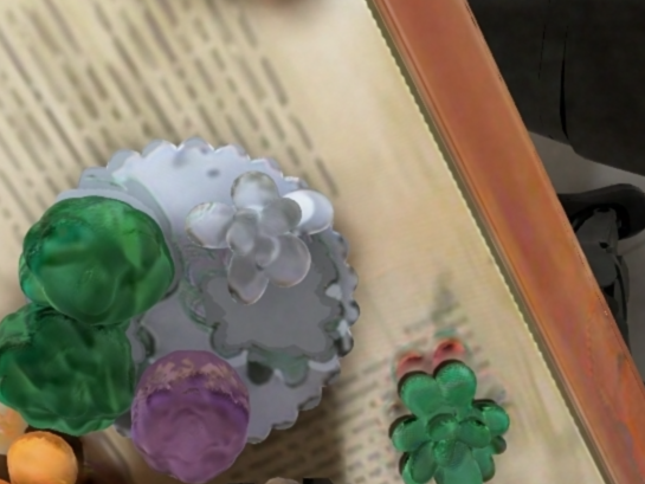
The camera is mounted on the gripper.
Answer this for the image: the spot at pixel <587, 98> closer to the camera than the spot at pixel <184, 437>? (yes/no)
Answer:
no
Answer this for the image: the green succulent near <458, 443> closer to the camera than the spot at pixel <565, 45>? (yes/no)
Answer:
yes
Answer this for the image: the purple flower near <172, 420> closer to the camera than the spot at pixel <464, 368>? (yes/no)
Answer:
yes
How far into the scene is the small white succulent near <255, 243>, counting from the camera?
Answer:
13.7 cm
